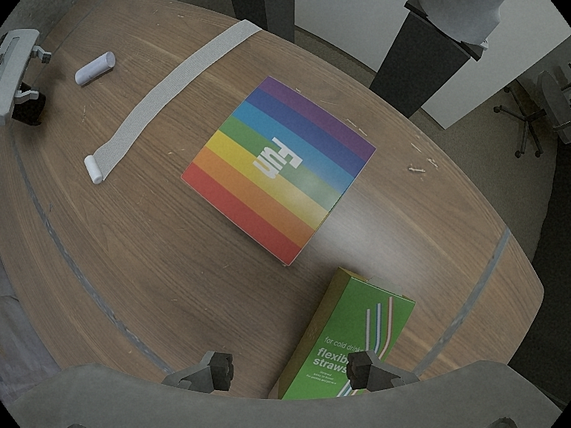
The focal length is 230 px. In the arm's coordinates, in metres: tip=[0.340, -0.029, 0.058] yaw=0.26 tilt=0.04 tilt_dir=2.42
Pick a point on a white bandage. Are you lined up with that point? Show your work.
White bandage: pixel (143, 117)
Going straight down, the gripper lands at: (290, 299)
Gap right in the image ≈ -0.203 m
Gap up in the image ≈ 0.231 m
Image right, in the arm's axes = (cos(yaw), sin(yaw)) = (cos(0.26), sin(0.26)) = (0.966, 0.257)
Image up, in the arm's axes = (-sin(yaw), cos(yaw)) = (-0.257, 0.966)
Move = gap right × image right + gap up × image up = -0.203 × (0.966, 0.257) + 0.231 × (-0.257, 0.966) = (-0.255, 0.171) m
New position = tip + move = (0.340, -0.029) + (-0.255, 0.171) = (0.085, 0.142) m
Distance to move = √((-0.255)² + 0.171²) = 0.307 m
Lined up (within 0.02 m)? 0.307 ≥ 0.02, so no
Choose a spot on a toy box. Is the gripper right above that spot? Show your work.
Toy box: pixel (279, 144)
Going straight down, the gripper lands at: (290, 299)
Gap right in the image ≈ -0.006 m
Gap up in the image ≈ 0.127 m
Image right, in the arm's axes = (cos(yaw), sin(yaw)) = (cos(0.26), sin(0.26)) = (0.966, 0.257)
Image up, in the arm's axes = (-sin(yaw), cos(yaw)) = (-0.257, 0.966)
Move = gap right × image right + gap up × image up = -0.006 × (0.966, 0.257) + 0.127 × (-0.257, 0.966) = (-0.038, 0.121) m
New position = tip + move = (0.340, -0.029) + (-0.038, 0.121) = (0.302, 0.092) m
Distance to move = √((-0.038)² + 0.121²) = 0.127 m
Lined up (within 0.02 m)? 0.127 ≥ 0.02, so no
